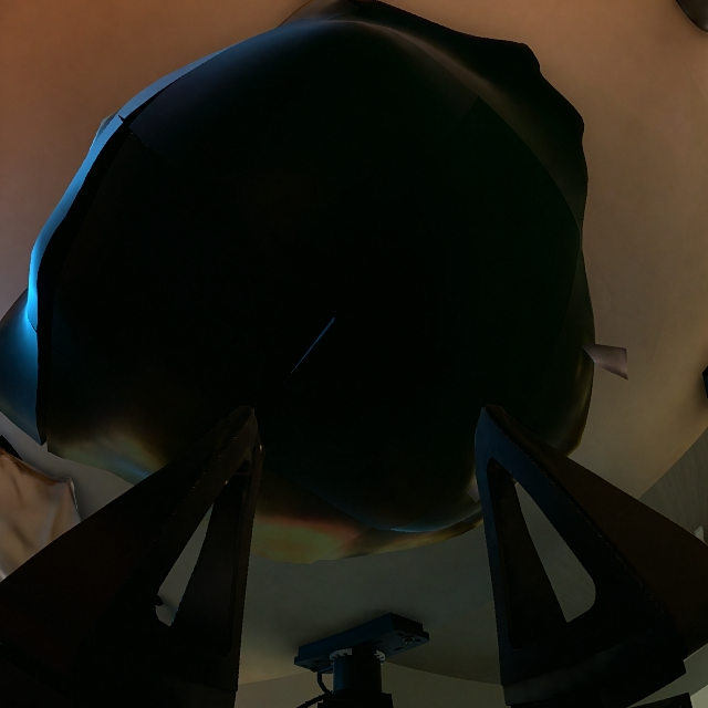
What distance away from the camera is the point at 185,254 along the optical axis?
8.8 centimetres

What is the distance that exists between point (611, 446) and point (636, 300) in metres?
0.139

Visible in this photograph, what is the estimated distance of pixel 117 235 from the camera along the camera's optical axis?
8.9 cm

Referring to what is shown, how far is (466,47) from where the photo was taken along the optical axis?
0.133 m

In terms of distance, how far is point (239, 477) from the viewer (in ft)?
0.269

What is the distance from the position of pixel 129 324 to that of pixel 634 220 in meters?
0.307

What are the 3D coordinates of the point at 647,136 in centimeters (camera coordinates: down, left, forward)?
(-16.3, -22.0, 16.9)

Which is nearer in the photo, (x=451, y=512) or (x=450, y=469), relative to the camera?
(x=450, y=469)

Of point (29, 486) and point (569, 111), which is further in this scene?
point (29, 486)

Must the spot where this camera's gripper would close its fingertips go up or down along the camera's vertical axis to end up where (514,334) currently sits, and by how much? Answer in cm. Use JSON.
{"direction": "up", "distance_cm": 2.5}

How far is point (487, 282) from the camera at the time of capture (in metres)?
0.100

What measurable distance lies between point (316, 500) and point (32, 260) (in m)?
0.156

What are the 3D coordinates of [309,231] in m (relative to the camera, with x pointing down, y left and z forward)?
(-0.029, 0.011, 0.081)

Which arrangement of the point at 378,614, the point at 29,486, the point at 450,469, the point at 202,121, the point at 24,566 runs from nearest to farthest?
the point at 24,566 → the point at 202,121 → the point at 450,469 → the point at 29,486 → the point at 378,614

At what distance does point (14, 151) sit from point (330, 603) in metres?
0.550

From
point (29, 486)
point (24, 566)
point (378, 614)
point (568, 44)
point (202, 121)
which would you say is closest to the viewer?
point (24, 566)

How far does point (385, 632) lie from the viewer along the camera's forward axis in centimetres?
33.1

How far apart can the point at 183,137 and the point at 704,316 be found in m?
0.400

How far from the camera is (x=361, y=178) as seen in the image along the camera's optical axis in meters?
0.079

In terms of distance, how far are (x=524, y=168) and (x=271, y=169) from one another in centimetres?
9.4

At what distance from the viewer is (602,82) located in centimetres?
15.7

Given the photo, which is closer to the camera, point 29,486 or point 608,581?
point 608,581

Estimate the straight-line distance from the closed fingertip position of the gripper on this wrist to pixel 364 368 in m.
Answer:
0.019

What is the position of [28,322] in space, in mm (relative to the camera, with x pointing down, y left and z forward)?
(-13, 134, 104)

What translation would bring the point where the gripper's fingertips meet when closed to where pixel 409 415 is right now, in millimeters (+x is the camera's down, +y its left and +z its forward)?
(1, -14, 21)

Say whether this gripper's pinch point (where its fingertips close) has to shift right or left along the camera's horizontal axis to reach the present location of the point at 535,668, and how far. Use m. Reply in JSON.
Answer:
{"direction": "right", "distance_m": 0.032}

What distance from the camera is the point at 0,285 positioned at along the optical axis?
0.676 feet
